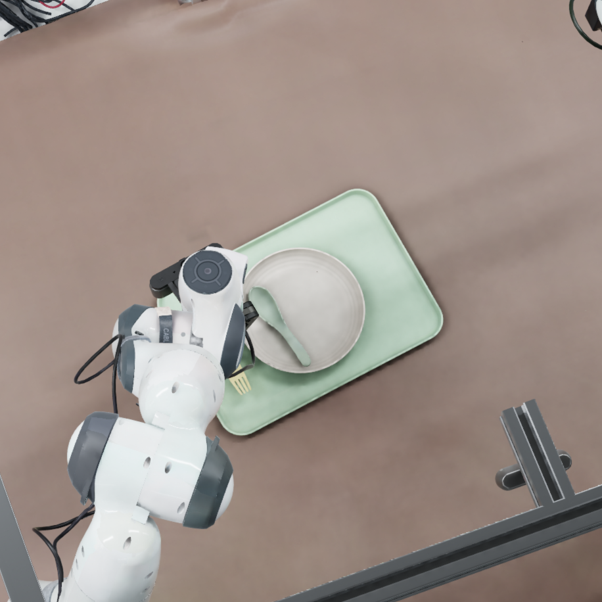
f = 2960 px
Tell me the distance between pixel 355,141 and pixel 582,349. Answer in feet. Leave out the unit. 1.6
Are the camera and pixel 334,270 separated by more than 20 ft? no
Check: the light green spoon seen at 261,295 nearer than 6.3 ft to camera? no
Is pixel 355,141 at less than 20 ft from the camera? yes
